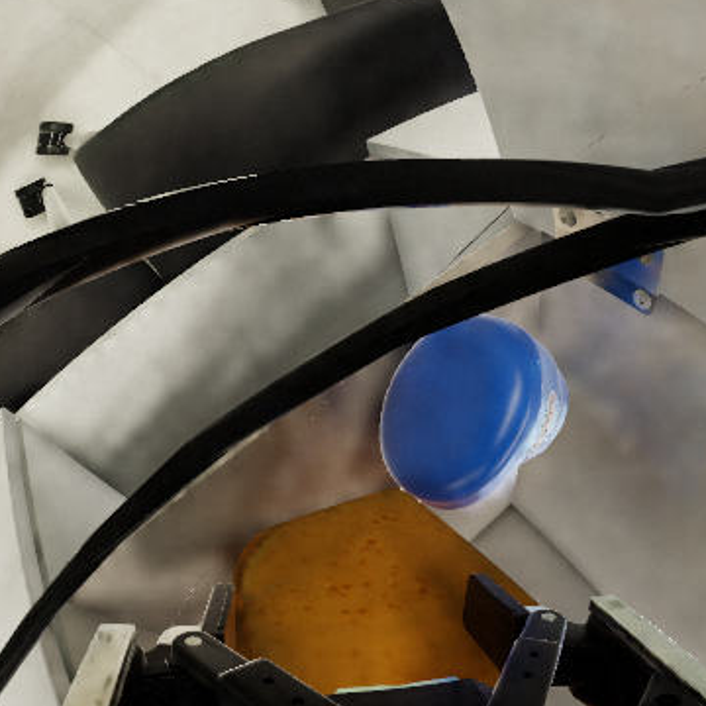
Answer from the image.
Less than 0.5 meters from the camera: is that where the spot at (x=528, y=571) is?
yes

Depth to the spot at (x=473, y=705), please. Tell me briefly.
Roughly 0.070 meters from the viewpoint.

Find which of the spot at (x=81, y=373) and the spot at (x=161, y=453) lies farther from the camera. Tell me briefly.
That's the spot at (x=161, y=453).

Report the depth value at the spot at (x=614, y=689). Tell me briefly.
0.084 meters from the camera.

